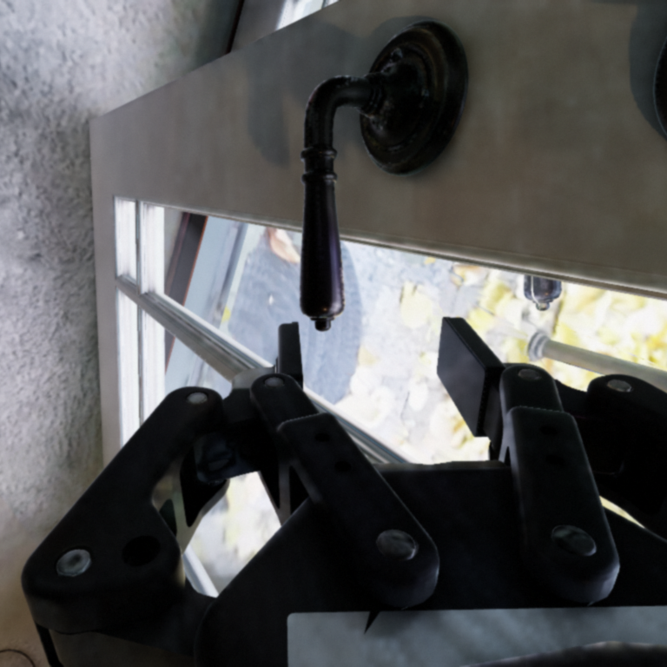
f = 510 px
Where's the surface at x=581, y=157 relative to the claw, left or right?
Right.
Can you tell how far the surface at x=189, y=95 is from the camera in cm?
50.3 cm.
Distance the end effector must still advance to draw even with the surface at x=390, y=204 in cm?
11.8 cm.
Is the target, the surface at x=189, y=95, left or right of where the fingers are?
Left.
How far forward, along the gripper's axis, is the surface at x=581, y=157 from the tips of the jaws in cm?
3.7 cm.
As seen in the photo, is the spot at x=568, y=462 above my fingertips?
No.
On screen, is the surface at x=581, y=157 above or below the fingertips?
Above.
